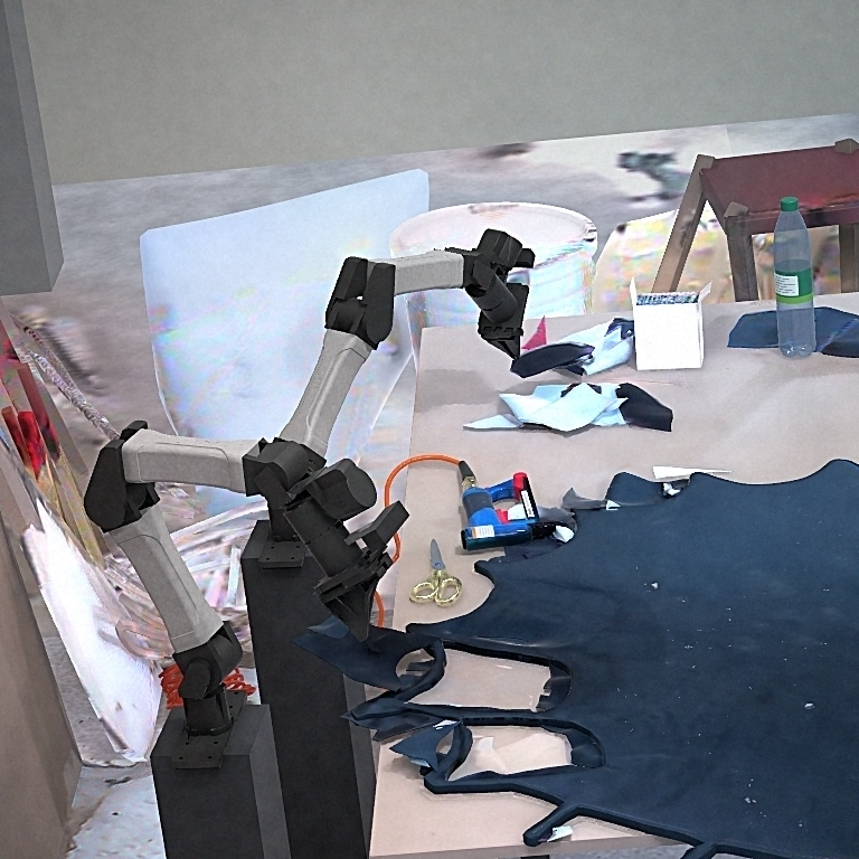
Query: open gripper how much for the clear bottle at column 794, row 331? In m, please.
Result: 0.06 metres
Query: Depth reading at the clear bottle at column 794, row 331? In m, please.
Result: 4.94 metres
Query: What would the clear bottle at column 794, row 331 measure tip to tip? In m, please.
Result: 0.26 metres
